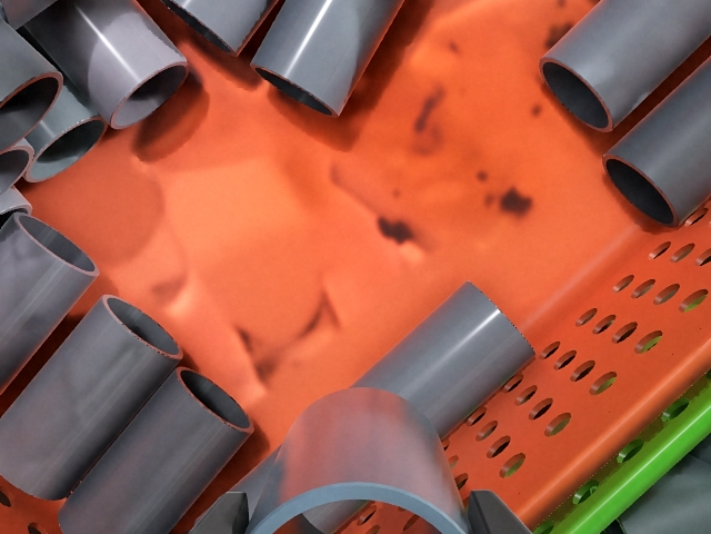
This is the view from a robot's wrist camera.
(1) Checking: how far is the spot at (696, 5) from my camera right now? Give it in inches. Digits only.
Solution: 8.9
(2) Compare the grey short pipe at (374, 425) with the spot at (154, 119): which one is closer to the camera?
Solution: grey short pipe at (374, 425)
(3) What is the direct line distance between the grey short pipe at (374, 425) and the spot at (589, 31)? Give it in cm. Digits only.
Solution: 16.0
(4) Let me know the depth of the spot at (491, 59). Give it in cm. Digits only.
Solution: 25.6
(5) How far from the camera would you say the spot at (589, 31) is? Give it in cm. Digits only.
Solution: 23.0
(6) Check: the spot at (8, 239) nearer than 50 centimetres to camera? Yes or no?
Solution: Yes
